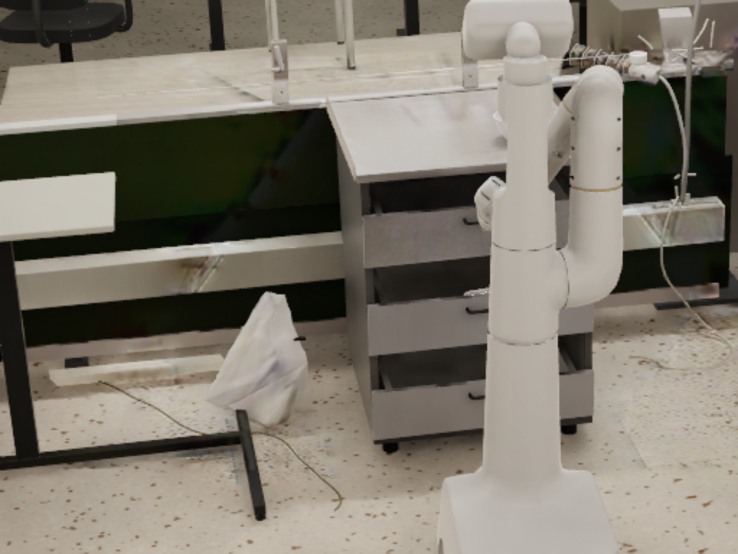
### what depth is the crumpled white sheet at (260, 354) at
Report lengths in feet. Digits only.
16.0

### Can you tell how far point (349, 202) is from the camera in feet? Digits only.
15.7

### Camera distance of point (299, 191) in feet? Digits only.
16.7

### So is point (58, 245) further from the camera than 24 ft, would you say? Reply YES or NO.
NO.

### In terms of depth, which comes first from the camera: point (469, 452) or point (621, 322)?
point (469, 452)

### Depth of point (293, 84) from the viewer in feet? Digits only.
17.5

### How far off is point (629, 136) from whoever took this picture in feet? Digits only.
16.9

